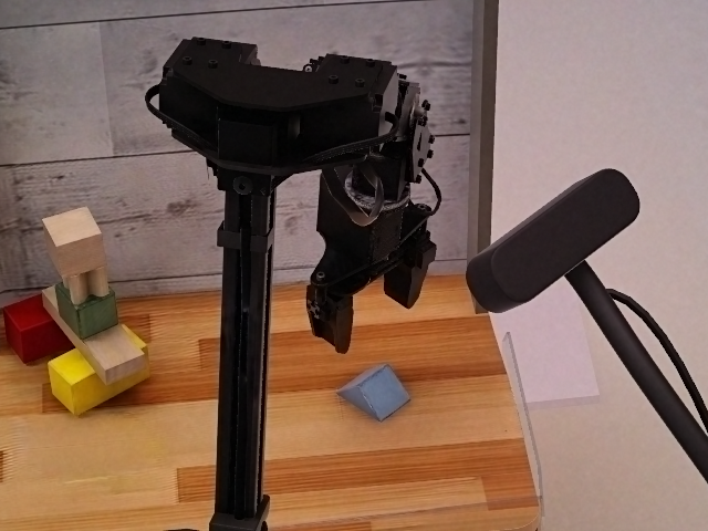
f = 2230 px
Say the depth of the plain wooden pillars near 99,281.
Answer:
The distance from the camera to the plain wooden pillars near 99,281 comes out to 140 centimetres.
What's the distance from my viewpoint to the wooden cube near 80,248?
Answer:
From the lens, the wooden cube near 80,248 is about 138 centimetres away.
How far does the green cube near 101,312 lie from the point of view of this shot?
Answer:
In this image, the depth of the green cube near 101,312 is roughly 142 centimetres.
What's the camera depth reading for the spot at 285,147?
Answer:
Along the camera's viewing axis, the spot at 285,147 is 99 centimetres out.
